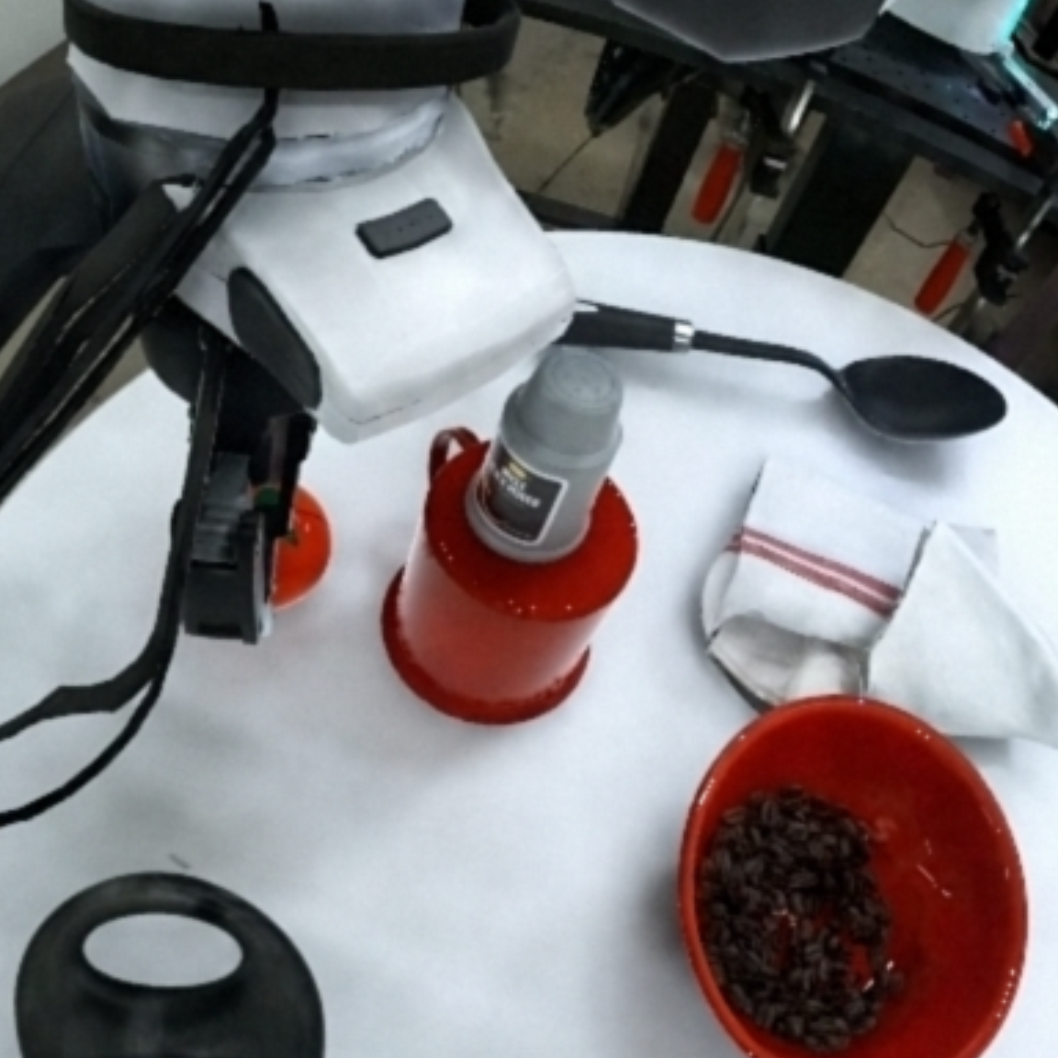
[request] In the real world, how wide is the grey plastic bottle at (x=549, y=469), in millimeters? Format: JSON
[reply] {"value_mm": 37}
[request] How far is the black spoon at (x=891, y=389) from me, looking through this camera, in millimeters? Format: JSON
[reply] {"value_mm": 521}
[request] What is the Euclidean distance between the black pot at (x=202, y=1020) and the red mug at (x=436, y=624), in millimeters? Format: JSON
[reply] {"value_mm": 173}
